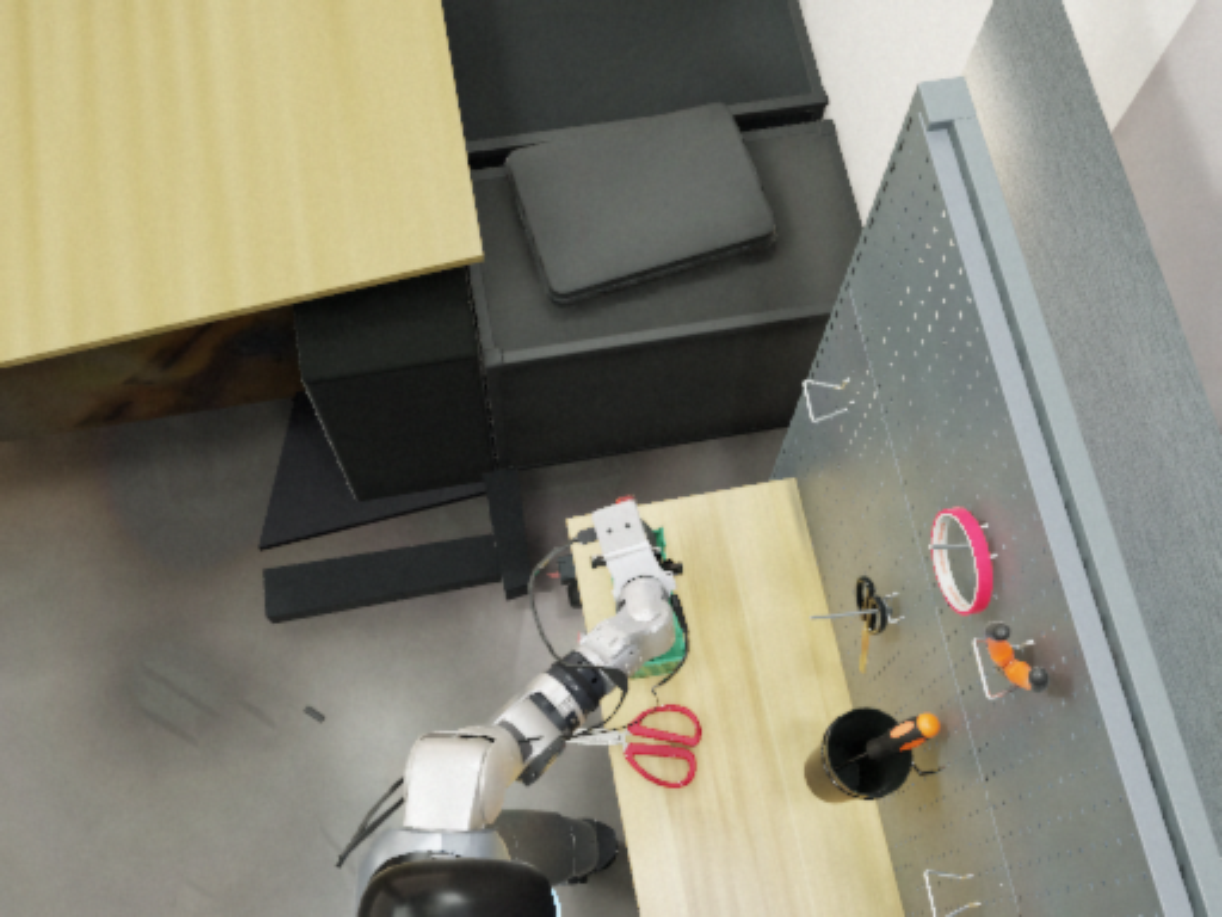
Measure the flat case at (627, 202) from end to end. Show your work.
Actual span ≈ 34.5 cm
Endpoints: (525, 233), (753, 166)
Span in the image = √((753 - 525)² + (233 - 166)²) = 238 px
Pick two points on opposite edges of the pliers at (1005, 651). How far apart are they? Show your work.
Actual span ≈ 5.6 cm
Endpoints: (985, 628), (1039, 692)
Span in the image = √((1039 - 985)² + (692 - 628)²) = 84 px
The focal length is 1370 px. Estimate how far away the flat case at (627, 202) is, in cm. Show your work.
Depth = focal length · actual span / span in the image = 1370 · 34.5 / 238 = 198.6 cm
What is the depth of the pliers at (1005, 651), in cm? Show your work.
Depth = focal length · actual span / span in the image = 1370 · 5.6 / 84 = 91.3 cm
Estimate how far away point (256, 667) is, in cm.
222.9
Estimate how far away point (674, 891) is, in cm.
155.1
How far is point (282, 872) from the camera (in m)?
2.118
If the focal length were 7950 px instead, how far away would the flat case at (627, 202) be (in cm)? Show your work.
Depth = focal length · actual span / span in the image = 7950 · 34.5 / 238 = 1152.4 cm
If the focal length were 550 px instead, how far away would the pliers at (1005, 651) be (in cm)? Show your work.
Depth = focal length · actual span / span in the image = 550 · 5.6 / 84 = 36.7 cm
